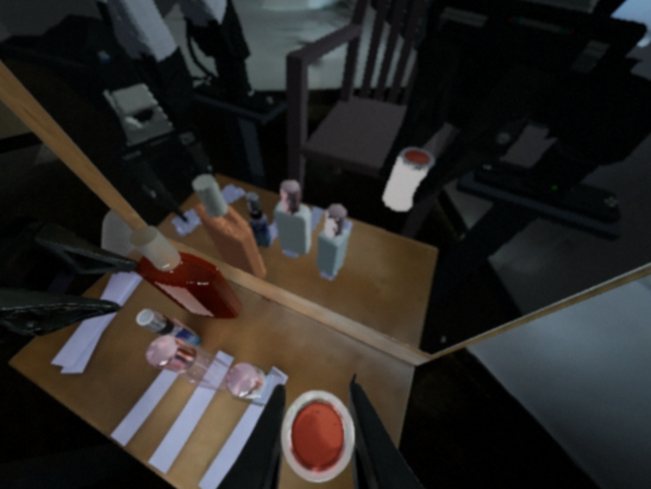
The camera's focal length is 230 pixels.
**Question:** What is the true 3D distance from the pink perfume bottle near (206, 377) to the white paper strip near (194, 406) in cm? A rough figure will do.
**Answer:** 7cm

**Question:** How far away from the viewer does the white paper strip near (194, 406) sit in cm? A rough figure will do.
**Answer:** 20cm

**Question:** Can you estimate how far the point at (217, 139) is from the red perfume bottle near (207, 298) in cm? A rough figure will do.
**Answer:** 15cm

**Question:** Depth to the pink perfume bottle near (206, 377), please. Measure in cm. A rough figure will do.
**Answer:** 16cm

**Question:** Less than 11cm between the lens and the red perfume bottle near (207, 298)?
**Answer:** no

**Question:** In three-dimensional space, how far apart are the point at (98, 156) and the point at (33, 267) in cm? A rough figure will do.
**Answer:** 14cm

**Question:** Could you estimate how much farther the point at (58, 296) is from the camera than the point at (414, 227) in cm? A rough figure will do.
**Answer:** 8cm

